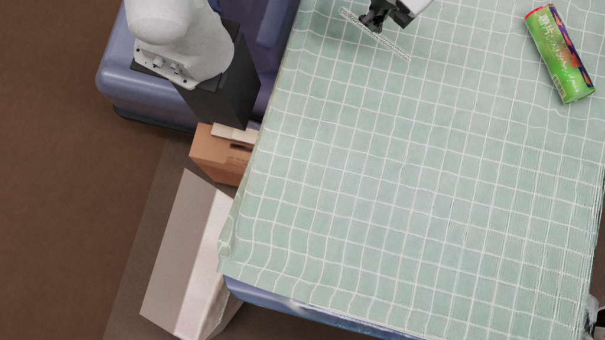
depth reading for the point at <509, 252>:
4.1 ft
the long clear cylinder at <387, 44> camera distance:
4.4 ft
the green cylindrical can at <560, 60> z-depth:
4.1 ft
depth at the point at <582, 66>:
4.1 ft
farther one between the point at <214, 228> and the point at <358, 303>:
The point at <214, 228>
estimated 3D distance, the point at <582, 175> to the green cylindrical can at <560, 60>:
0.8 ft
